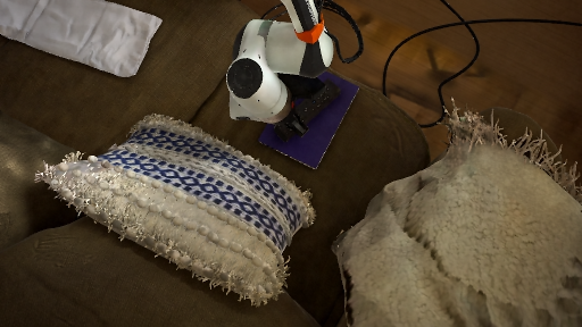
the cream blanket at <414, 244> z-depth	112.1 cm
the point at <371, 274> to the cream blanket at <414, 244> dist	9.9 cm
farther from camera (the point at <570, 36> vs the point at <508, 258>)	the point at <570, 36>
lens-to-point at <546, 261> distance	103.7 cm
the point at <266, 231> depth value	111.8 cm
the point at <297, 57> z-depth	108.0 cm
Euclidean distance the point at <508, 258> to the point at <266, 231>	43.7 cm
proximity winner the point at <371, 274> vs the point at <125, 313>	the point at <125, 313>
